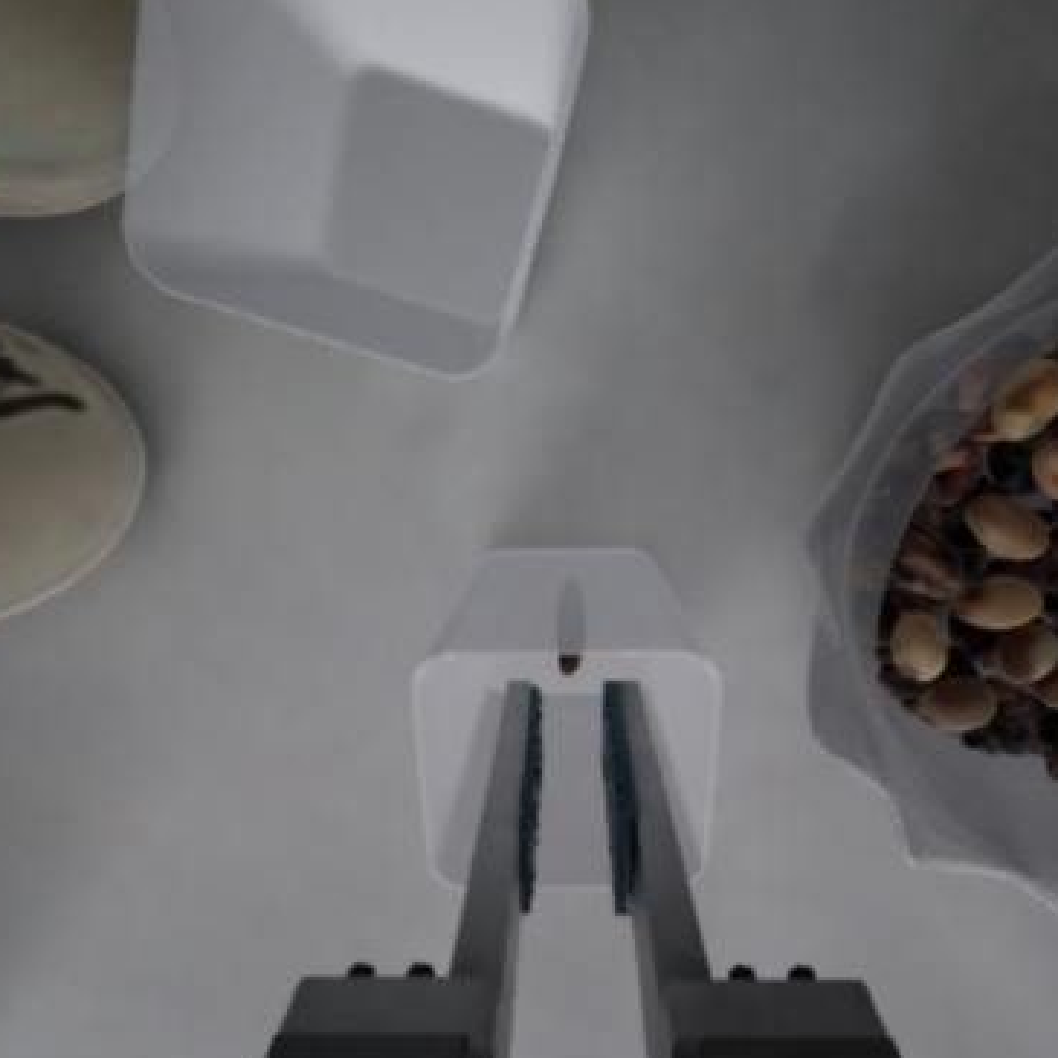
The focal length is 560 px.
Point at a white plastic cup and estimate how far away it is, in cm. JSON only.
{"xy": [276, 13], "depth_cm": 10.8}
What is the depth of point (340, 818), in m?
0.21
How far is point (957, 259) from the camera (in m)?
0.15
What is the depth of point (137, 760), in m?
0.20
